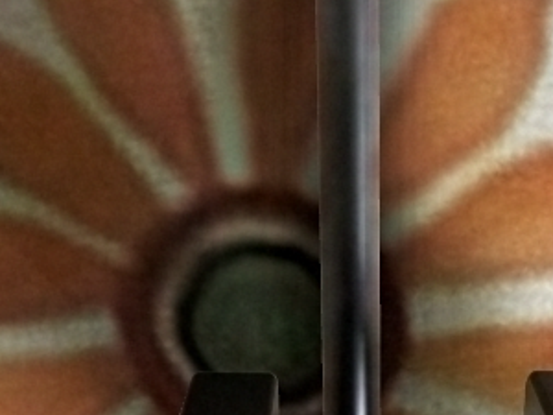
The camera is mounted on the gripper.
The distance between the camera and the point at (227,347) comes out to 102 millimeters.
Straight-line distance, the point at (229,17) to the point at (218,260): 22 millimeters.
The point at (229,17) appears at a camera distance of 95 millimeters.
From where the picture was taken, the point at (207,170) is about 98 millimeters away.
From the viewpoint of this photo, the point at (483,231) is 98 millimeters away.
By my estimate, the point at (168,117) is 97 millimeters from the camera.
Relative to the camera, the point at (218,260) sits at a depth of 100 millimeters.
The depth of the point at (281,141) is 97 millimeters.
